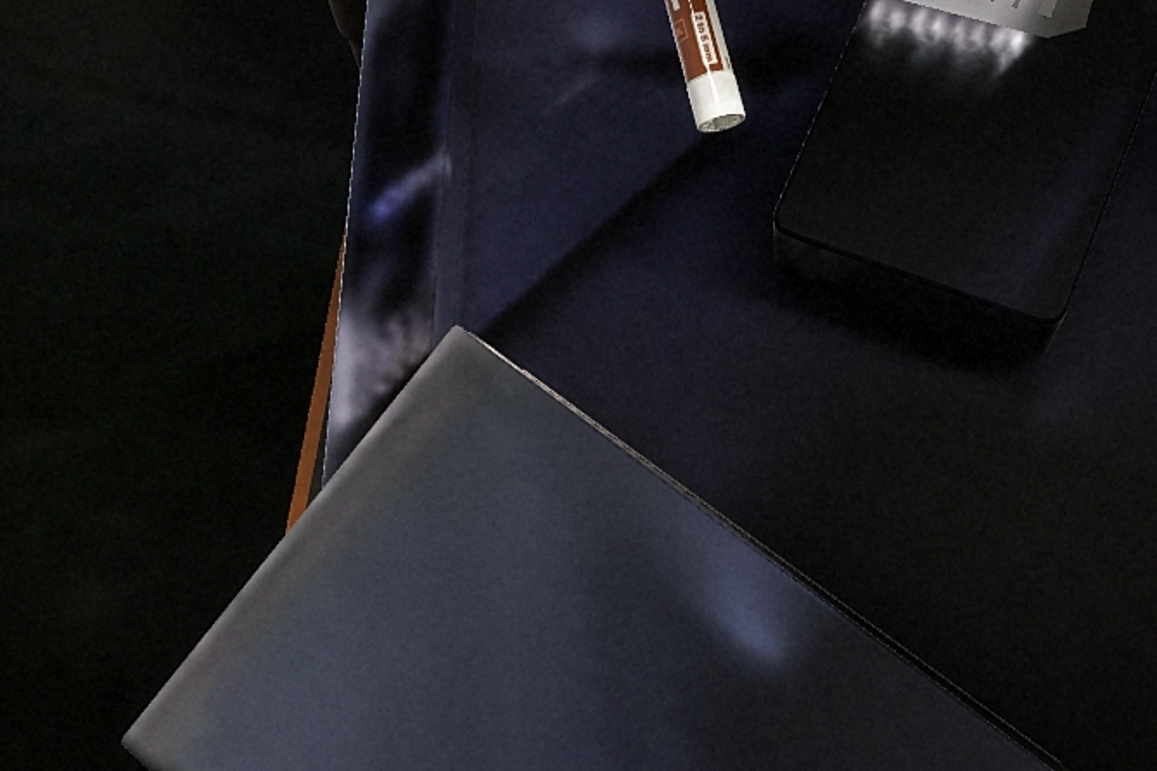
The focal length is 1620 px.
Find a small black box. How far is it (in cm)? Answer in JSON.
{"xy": [1019, 95], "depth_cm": 62.8}
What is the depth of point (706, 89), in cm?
58.6
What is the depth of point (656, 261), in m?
0.694
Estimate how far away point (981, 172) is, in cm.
62.1
